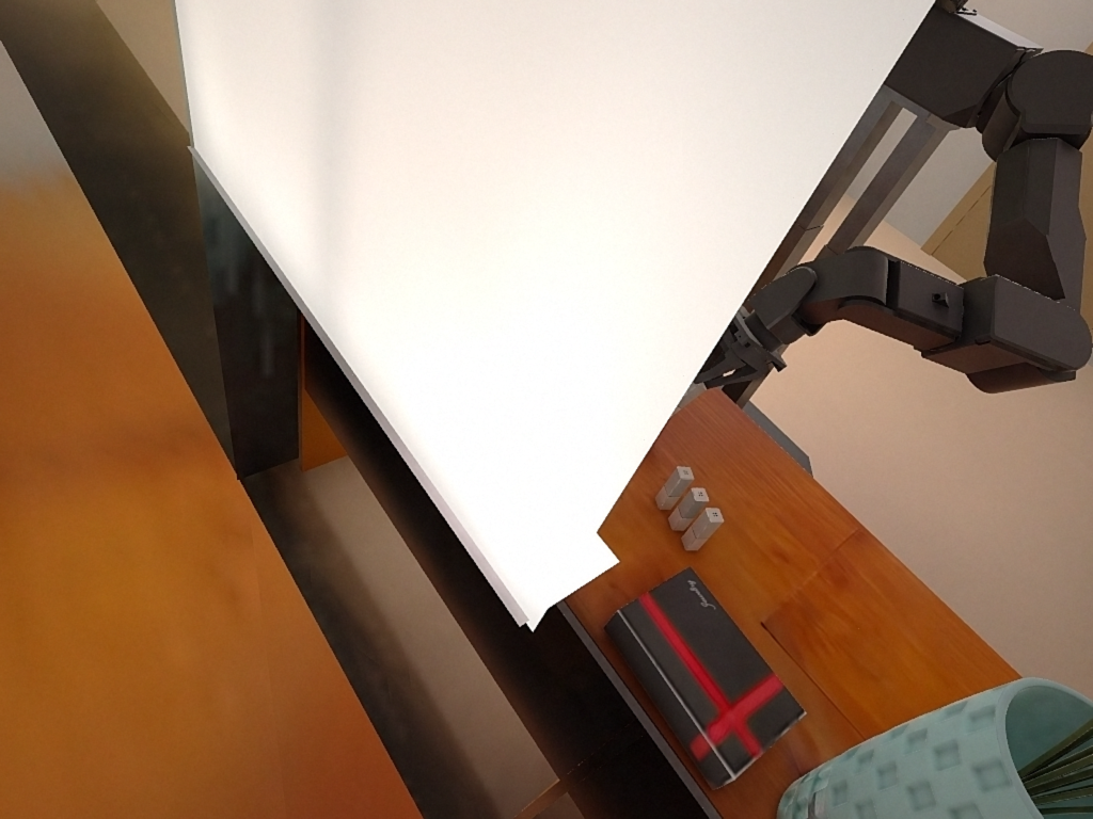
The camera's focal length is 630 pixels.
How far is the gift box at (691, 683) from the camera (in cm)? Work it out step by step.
True size ≈ 13.8 cm
Edges: (657, 707), (751, 643)
Size in pixels = √((751 - 657)² + (707 - 643)²) = 114 px
Distance from the camera = focal length × true size / size in pixels = 630 × 13.8 / 114 = 76.3 cm
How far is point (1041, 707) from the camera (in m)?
0.52
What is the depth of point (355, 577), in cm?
150.2
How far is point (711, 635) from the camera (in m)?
0.75
